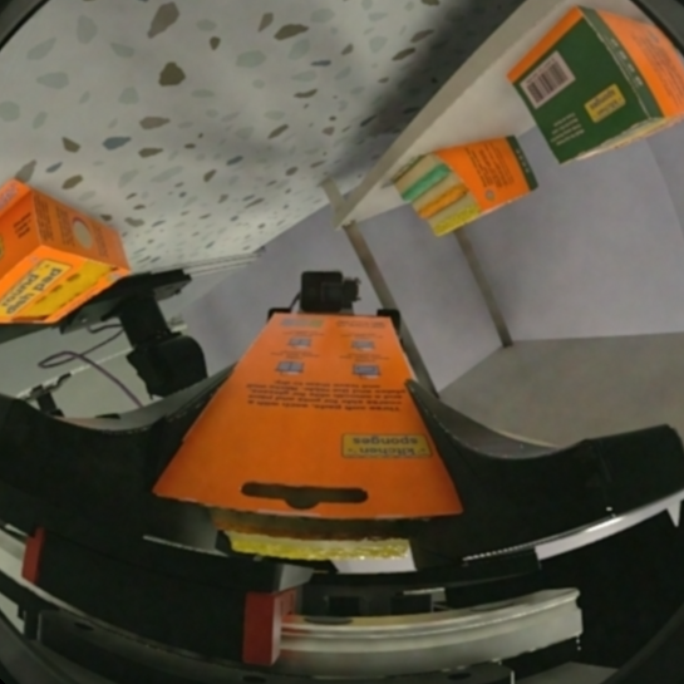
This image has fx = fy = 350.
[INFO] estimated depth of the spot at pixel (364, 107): 10 in
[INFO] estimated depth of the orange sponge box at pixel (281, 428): 4 in
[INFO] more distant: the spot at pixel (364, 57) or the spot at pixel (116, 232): The spot at pixel (116, 232)
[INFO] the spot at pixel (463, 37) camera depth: 7 in
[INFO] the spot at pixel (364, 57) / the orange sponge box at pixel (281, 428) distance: 10 in
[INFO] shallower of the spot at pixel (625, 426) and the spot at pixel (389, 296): The spot at pixel (625, 426)
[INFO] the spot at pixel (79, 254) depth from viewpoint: 7 in
